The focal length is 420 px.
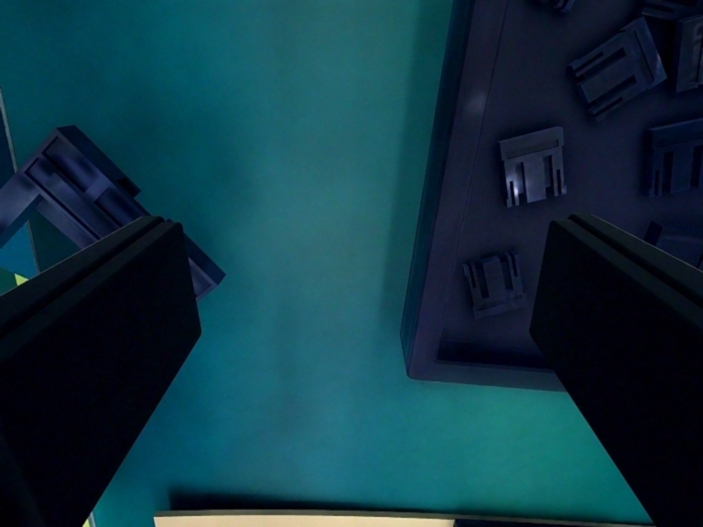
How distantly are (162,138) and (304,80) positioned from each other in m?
0.053

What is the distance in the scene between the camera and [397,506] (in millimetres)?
214

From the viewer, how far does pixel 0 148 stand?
1.459ft

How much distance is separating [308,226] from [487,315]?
0.072 m

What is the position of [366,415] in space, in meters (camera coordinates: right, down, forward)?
(0.007, 0.069, 0.191)

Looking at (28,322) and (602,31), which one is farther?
(602,31)

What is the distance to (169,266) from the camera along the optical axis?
0.215 feet

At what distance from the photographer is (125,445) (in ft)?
0.175

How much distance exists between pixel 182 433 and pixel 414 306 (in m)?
0.130

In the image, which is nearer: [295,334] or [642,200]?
[642,200]

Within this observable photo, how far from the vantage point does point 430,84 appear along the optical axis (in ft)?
0.446

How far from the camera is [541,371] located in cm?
15.0

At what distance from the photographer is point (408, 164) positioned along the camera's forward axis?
0.146m

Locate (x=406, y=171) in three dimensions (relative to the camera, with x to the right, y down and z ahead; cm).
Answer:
(1.9, -3.2, 14.7)

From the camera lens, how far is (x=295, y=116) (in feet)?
0.461

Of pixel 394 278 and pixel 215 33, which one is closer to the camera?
pixel 215 33

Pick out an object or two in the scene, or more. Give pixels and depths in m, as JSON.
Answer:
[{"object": "plastic latch", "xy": [667, 161], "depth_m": 0.130}]

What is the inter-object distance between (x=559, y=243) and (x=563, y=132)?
0.080 m
